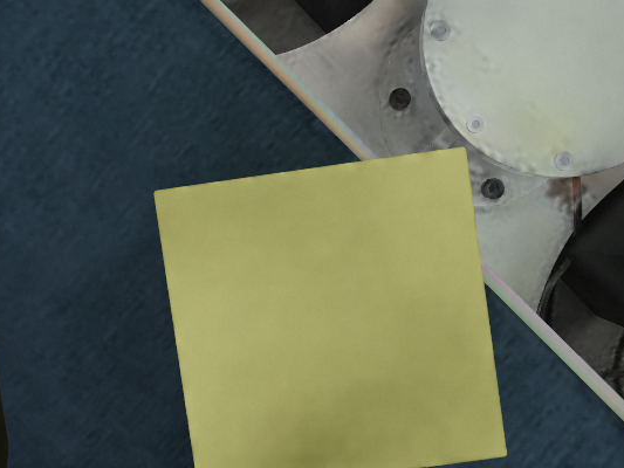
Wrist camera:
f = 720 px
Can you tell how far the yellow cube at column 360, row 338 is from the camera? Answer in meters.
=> 0.160 m
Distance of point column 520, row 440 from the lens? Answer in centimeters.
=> 23.0 cm
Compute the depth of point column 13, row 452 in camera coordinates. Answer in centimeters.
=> 23.5 cm
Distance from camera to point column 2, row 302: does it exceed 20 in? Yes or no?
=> no
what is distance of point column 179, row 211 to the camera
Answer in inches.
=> 6.3 in
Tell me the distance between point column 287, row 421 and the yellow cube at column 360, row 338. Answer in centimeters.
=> 2.5 cm
